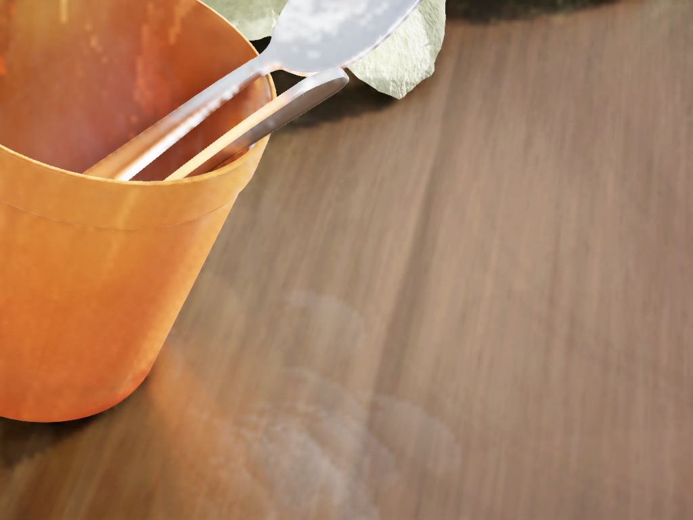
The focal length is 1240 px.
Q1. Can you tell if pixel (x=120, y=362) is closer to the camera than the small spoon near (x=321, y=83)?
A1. no

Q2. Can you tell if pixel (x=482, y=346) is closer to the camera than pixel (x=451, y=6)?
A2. yes

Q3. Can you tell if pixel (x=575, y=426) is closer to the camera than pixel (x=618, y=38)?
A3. yes

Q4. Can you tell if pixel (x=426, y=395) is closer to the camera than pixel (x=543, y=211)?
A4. yes

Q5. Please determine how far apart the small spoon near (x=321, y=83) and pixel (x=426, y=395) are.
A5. 12.4 cm

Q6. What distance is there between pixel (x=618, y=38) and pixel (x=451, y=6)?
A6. 6.1 cm

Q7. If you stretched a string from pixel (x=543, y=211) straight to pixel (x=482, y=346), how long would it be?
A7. 6.0 cm

